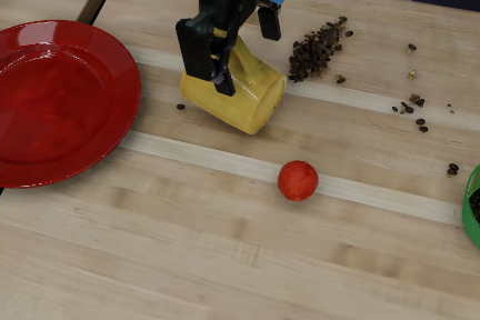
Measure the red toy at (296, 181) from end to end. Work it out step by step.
Physical span ≈ 4.5 cm
Endpoints: (282, 195), (312, 166)
Span in pixels = √((312 - 282)² + (195 - 166)²) = 42 px
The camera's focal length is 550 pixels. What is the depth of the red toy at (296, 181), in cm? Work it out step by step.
Distance = focal length · physical span / span in pixels = 550 · 4.5 / 42 = 58.9 cm
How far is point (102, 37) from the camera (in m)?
0.722
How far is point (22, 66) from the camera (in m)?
0.728
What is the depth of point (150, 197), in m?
0.624
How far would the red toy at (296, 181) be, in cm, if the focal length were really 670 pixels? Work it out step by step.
Distance = focal length · physical span / span in pixels = 670 · 4.5 / 42 = 71.8 cm
